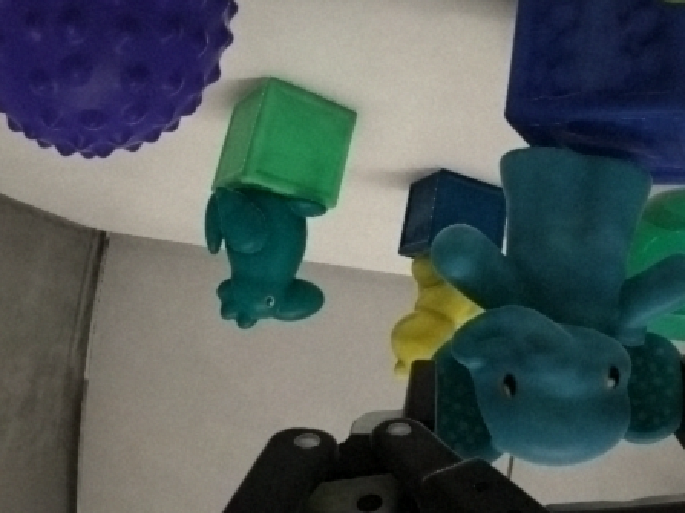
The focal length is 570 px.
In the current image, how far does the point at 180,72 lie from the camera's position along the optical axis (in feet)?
0.482

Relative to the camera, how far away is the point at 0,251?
949mm

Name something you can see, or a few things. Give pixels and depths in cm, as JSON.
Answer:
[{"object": "dark teal animal toy", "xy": [278, 254], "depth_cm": 28.7}, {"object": "green block", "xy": [298, 121], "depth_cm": 28.6}, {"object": "purple spiky ball", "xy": [144, 6], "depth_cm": 12.9}]

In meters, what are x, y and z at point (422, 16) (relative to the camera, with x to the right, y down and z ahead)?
(0.028, -0.090, 0.200)

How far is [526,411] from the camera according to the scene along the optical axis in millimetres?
127

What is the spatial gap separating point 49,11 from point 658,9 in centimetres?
15.8

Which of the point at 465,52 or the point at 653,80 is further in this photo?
the point at 465,52

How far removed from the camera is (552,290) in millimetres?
139

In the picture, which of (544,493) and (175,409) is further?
(175,409)

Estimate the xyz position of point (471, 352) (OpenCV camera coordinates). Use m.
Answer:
(0.031, 0.024, 0.135)

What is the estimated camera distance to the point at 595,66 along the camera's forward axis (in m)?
0.135

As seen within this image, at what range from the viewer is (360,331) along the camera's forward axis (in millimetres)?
926

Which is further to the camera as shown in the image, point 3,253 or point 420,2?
point 3,253

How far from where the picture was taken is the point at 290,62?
0.261 metres

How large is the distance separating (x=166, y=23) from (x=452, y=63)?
0.135 metres

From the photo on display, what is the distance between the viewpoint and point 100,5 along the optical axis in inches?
4.85

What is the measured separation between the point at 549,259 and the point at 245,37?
175 millimetres

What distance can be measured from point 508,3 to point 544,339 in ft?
0.395
